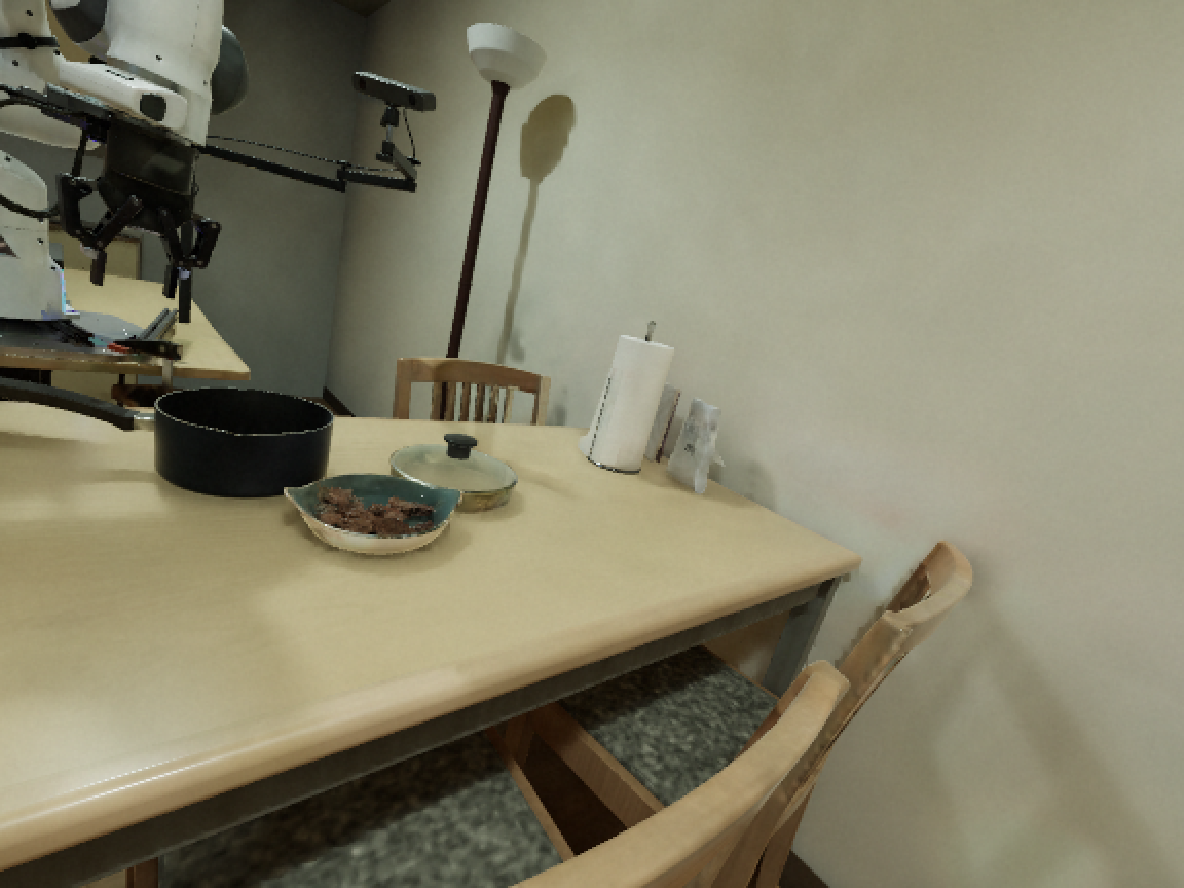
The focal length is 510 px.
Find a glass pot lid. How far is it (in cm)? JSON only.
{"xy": [457, 463], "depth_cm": 79.5}
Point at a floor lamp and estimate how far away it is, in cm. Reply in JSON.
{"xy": [506, 48], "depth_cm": 151.6}
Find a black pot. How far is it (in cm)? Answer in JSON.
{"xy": [272, 440], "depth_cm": 63.0}
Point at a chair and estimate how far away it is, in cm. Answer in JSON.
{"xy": [539, 383], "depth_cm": 155.7}
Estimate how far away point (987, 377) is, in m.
0.87
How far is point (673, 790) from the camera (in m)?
0.78
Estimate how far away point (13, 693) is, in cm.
33.9
